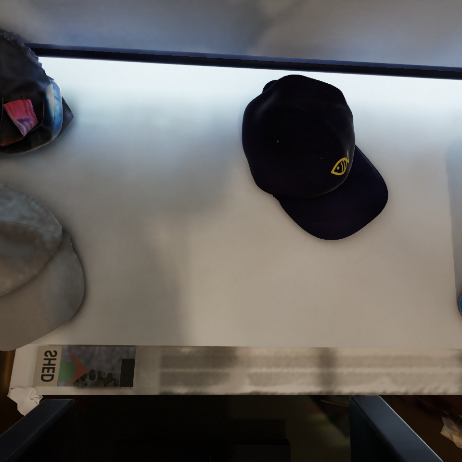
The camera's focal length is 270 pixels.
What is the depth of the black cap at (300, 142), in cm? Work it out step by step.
Real size ≈ 26.0 cm
Opposite edges: (271, 80), (346, 237)
Apparent size = √((346 - 271)² + (237 - 80)²) = 174 px
Distance from the camera = focal length · real size / apparent size = 270 · 26.0 / 174 = 40.3 cm
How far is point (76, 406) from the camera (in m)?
0.743
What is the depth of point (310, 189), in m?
0.386
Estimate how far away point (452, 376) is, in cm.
52.6
